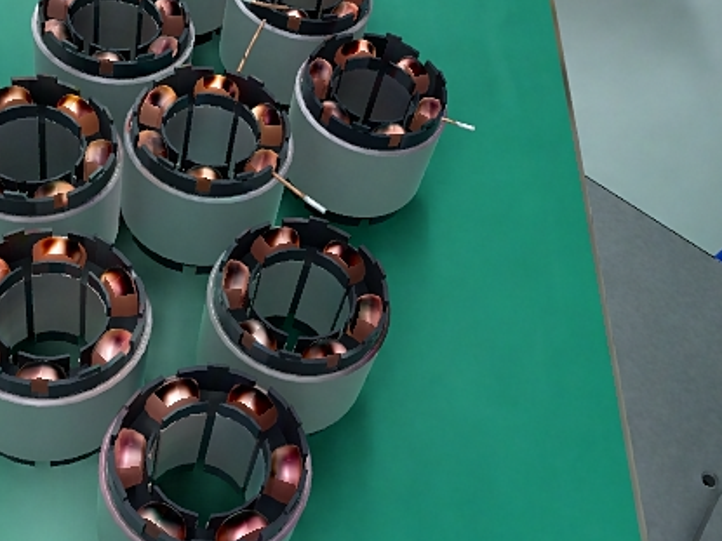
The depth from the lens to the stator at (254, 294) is 26 cm.
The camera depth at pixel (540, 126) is 35 cm.
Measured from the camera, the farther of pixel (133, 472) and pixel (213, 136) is pixel (213, 136).
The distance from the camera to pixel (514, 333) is 30 cm.
